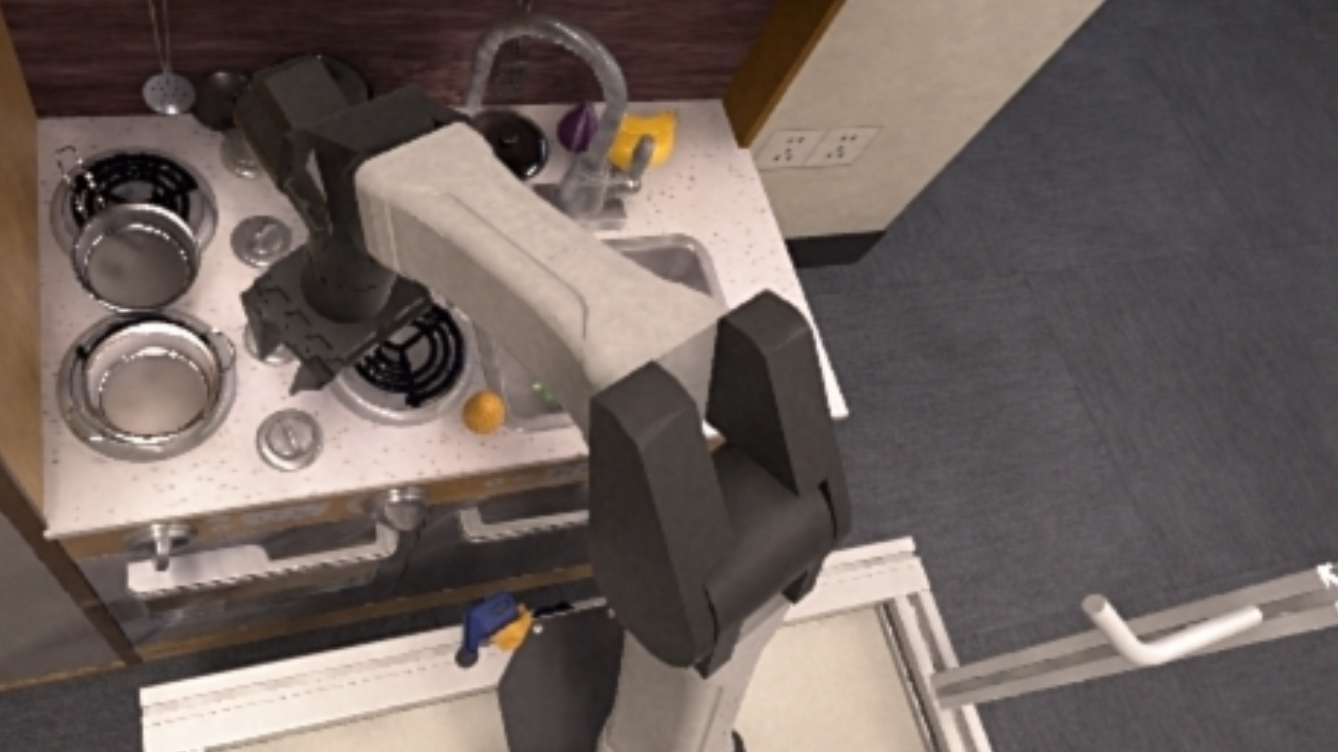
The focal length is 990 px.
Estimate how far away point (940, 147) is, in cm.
147.0
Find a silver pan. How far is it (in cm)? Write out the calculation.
Position in the image: (141, 386)
Endpoints: (82, 377), (218, 391)
Span in pixels = √((218 - 82)² + (391 - 377)²) = 137 px
Real span ≈ 9.6 cm
Distance = focal length · real span / span in pixels = 990 · 9.6 / 137 = 69.4 cm
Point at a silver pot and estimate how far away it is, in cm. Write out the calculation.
Position in the image: (135, 249)
Endpoints: (80, 285), (134, 204)
Span in pixels = √((134 - 80)² + (285 - 204)²) = 97 px
Real span ≈ 7.9 cm
Distance = focal length · real span / span in pixels = 990 · 7.9 / 97 = 80.6 cm
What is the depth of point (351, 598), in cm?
116.8
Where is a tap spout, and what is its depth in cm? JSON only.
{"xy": [485, 42], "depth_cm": 80.9}
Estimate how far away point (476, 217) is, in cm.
42.2
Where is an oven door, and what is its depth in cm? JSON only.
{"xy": [193, 575], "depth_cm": 84.5}
